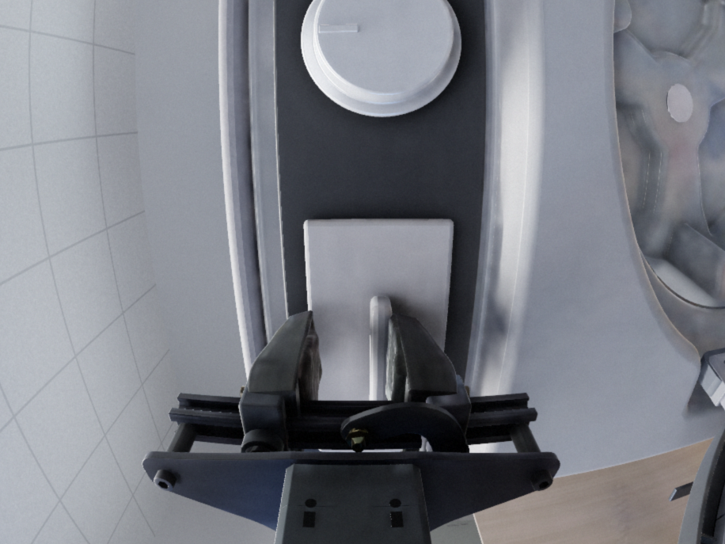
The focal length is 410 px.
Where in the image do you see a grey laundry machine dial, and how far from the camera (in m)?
[404, 51], 0.102 m

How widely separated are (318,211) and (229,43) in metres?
0.065

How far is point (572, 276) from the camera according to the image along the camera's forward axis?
129 millimetres

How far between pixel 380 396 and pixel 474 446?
5.8 centimetres

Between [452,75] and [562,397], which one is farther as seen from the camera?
[562,397]

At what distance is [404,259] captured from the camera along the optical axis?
5.42 inches

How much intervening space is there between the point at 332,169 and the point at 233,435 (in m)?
0.087

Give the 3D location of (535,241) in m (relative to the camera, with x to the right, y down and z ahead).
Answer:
(0.056, -0.009, 0.125)

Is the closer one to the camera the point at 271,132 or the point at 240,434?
the point at 240,434

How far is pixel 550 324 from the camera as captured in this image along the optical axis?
0.135 meters

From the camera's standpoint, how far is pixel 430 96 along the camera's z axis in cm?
11.8

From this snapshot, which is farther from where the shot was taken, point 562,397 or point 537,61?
point 562,397

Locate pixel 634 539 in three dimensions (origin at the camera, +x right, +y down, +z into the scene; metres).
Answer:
(0.455, 0.448, 0.482)

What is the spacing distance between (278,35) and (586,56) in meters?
0.098

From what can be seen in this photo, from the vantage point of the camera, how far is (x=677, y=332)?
142mm

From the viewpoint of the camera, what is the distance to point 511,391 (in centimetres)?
14.4

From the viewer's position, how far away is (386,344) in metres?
0.136

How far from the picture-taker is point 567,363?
0.141 metres
